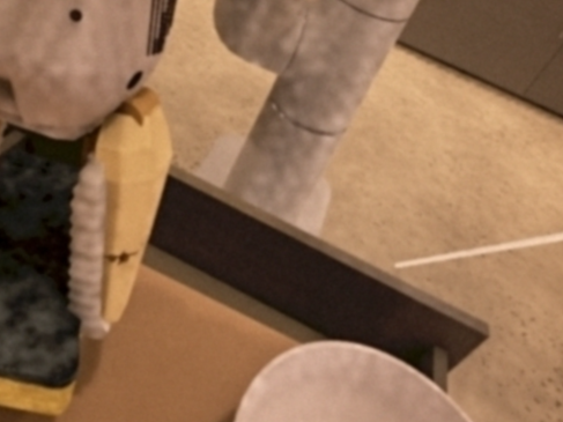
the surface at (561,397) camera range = 6 ft
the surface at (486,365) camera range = 5 ft
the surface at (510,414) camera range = 5 ft
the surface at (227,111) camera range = 7 ft
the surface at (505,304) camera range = 6 ft
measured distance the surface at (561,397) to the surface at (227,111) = 5 ft
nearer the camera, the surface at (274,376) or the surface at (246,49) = The surface at (274,376)
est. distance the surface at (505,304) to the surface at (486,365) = 1 ft
